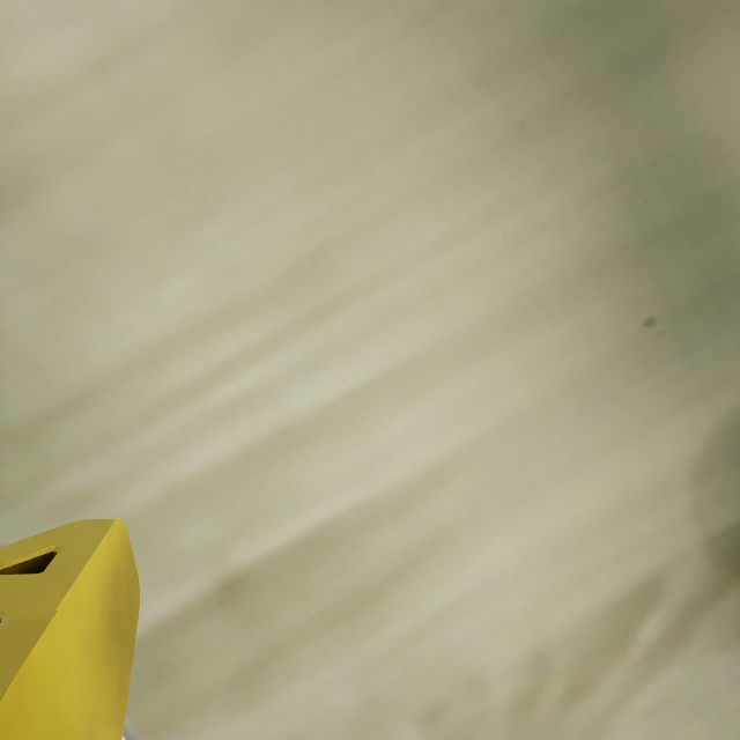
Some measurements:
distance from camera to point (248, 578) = 342 millimeters
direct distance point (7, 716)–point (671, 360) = 310 millimeters
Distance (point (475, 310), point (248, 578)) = 141 millimeters
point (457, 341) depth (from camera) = 332 millimeters
